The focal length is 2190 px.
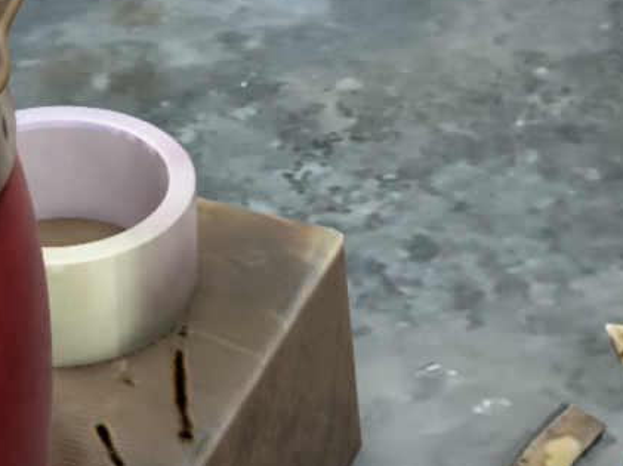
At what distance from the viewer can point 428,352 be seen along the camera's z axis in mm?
927

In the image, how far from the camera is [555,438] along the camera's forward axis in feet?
2.863

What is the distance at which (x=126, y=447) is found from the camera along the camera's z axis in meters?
0.717

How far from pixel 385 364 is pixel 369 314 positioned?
0.035m

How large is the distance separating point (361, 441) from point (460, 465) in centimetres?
4.1

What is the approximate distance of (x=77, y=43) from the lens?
1.131 meters

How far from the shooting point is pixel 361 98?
109.2cm

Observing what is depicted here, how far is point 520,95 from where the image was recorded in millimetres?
1096

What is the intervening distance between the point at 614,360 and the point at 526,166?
149 mm

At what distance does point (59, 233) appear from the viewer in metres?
0.815

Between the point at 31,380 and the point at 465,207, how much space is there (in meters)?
0.495

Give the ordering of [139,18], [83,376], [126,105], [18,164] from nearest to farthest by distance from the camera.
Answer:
[18,164] → [83,376] → [126,105] → [139,18]

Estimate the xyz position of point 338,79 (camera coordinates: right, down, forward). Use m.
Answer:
(0.013, -0.078, 1.106)

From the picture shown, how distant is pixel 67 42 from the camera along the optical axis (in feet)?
3.713

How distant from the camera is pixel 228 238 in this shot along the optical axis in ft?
2.670

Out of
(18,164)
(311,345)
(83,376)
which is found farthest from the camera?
(311,345)

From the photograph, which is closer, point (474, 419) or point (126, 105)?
point (474, 419)

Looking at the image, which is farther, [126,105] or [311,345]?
[126,105]

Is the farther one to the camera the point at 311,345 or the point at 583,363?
the point at 583,363

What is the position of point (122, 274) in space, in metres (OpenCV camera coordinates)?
(-0.064, 0.014, 0.735)

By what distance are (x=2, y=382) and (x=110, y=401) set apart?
0.213m

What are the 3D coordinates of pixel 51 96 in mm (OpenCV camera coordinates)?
(-130, -68, 1088)

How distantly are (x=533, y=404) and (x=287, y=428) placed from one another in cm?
15.0
